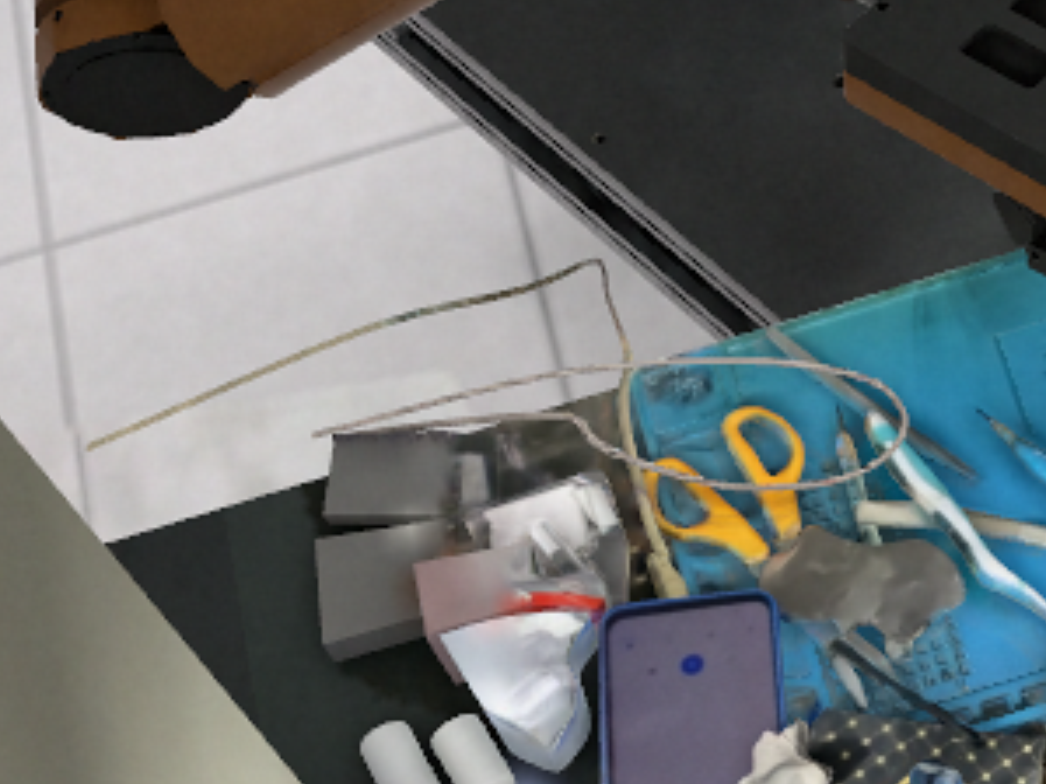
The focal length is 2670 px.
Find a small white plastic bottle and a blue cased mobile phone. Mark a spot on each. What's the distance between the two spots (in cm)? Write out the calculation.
Small white plastic bottle: at (477, 747), depth ≈ 117.7 cm
Blue cased mobile phone: at (659, 771), depth ≈ 115.2 cm
Difference in the image plane ≈ 8.2 cm
Depth difference = 117.7 − 115.2 = 2.5 cm
Straight-line distance = √(difference in the image plane² + depth difference²) = √(8.2² + 2.5²) = 8.6 cm
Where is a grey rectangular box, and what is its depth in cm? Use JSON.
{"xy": [400, 467], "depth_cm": 127.5}
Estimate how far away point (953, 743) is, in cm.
115.8
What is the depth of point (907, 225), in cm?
168.6
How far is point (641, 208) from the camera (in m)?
1.73
